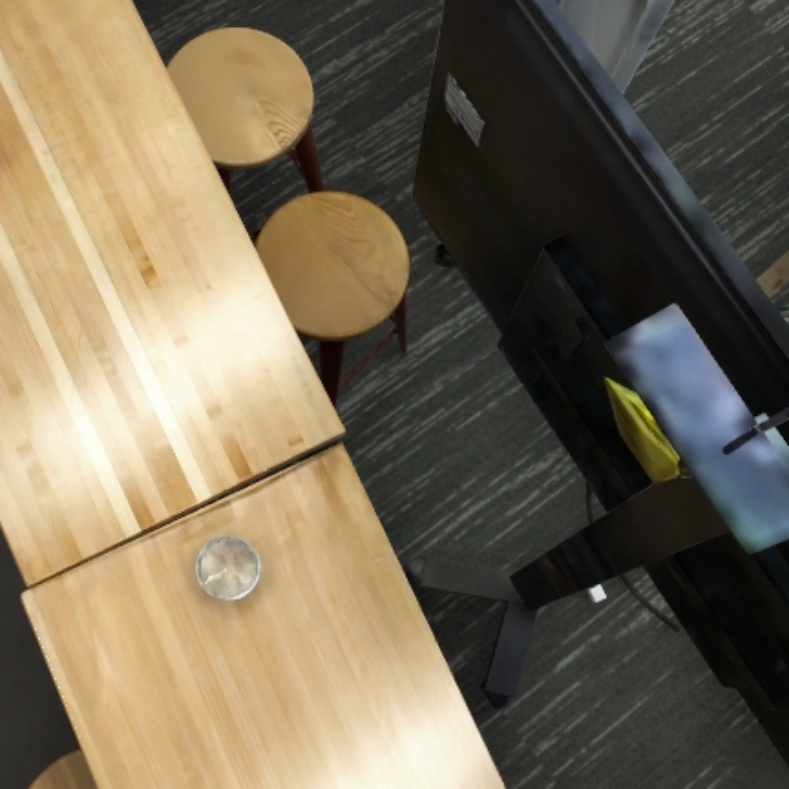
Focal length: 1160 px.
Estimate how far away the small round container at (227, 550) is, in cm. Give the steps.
Actual size ≈ 10.6 cm
Edges: (195, 568), (261, 568)
Size in pixels = 261 - 195 = 66 px
Depth = focal length * actual size / size in pixels = 1160 * 10.6 / 66 = 186.3 cm
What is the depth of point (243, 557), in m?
1.915
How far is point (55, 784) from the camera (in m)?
2.153
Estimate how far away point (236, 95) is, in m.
2.495
